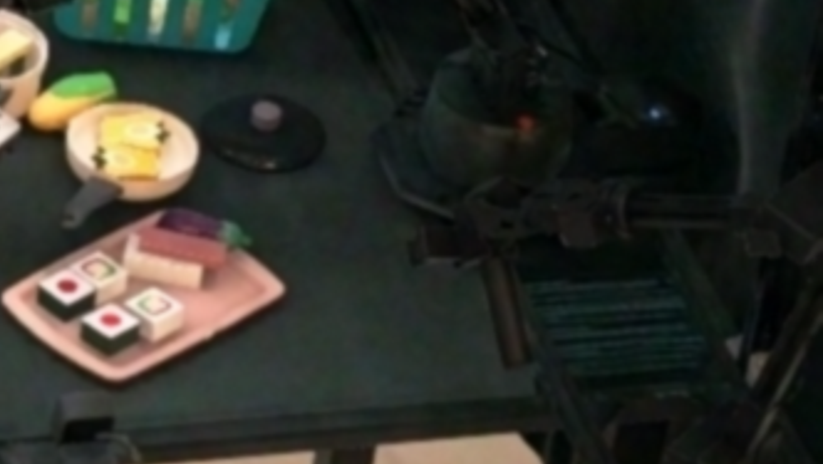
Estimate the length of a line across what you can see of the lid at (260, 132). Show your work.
True size: about 11.5 cm
Endpoints: (201, 132), (326, 132)
Size in the image = 326 - 201 = 125 px
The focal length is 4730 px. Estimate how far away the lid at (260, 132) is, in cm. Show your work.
Depth = focal length * true size / size in the image = 4730 * 11.5 / 125 = 435.2 cm
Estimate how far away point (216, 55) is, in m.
4.379
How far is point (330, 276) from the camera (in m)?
4.125
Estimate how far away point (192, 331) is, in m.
4.040
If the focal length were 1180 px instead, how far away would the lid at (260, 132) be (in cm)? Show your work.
Depth = focal length * true size / size in the image = 1180 * 11.5 / 125 = 108.6 cm
